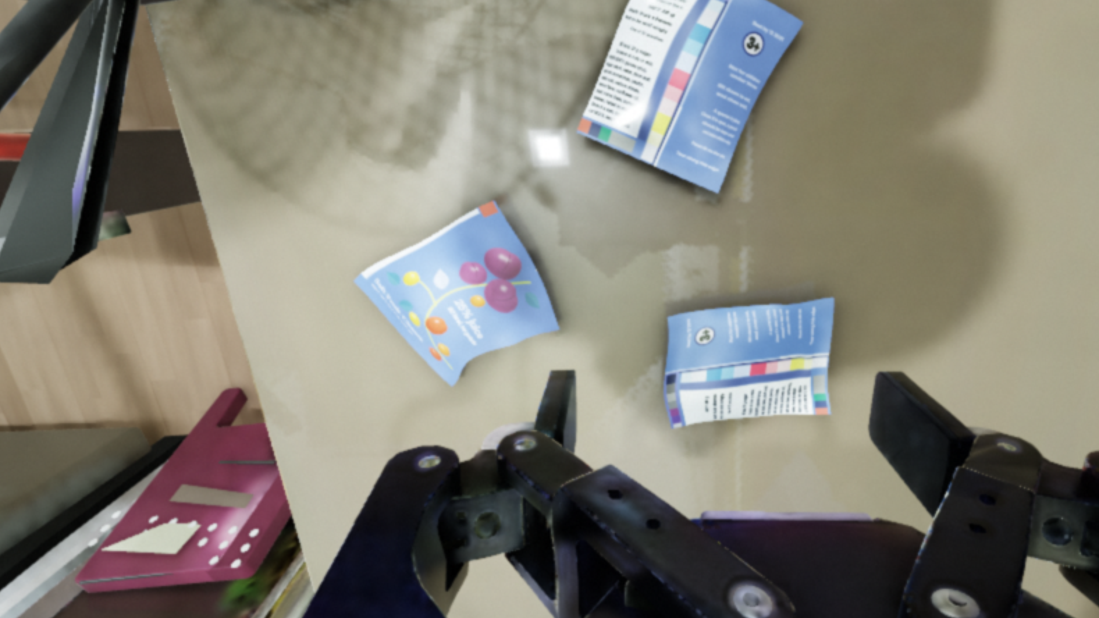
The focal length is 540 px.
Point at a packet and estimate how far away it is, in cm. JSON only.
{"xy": [719, 66], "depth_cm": 21.6}
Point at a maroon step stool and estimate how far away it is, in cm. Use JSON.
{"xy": [187, 531], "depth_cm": 94.8}
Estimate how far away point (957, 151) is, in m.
0.234
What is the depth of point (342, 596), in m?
0.075
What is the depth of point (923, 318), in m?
0.258
